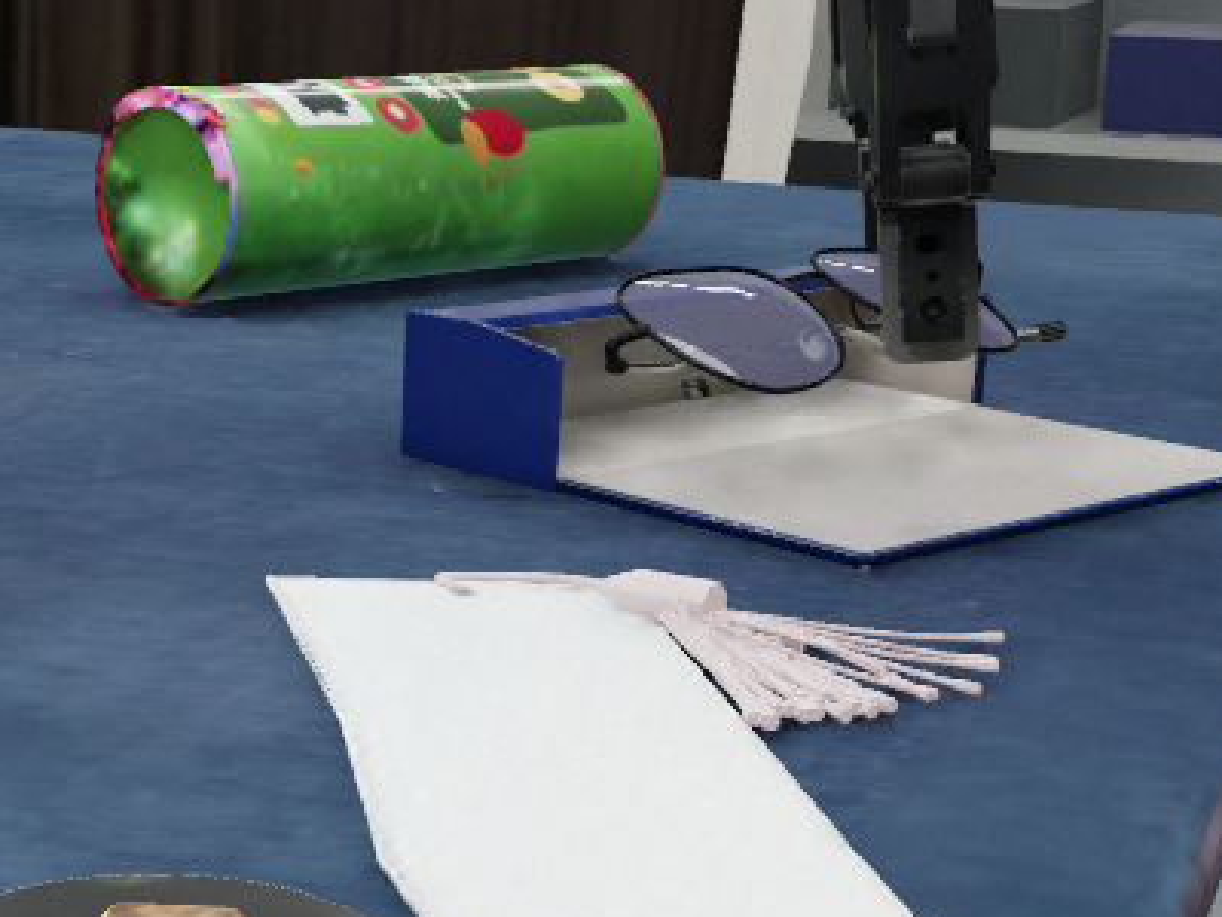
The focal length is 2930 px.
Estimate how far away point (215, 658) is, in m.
0.531
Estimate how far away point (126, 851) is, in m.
0.430
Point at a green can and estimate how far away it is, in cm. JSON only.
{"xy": [313, 157], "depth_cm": 91.2}
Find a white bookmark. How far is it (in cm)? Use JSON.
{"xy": [606, 805], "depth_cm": 44.8}
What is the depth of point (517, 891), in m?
0.411
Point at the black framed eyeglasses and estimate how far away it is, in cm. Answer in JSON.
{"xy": [743, 340], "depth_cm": 66.3}
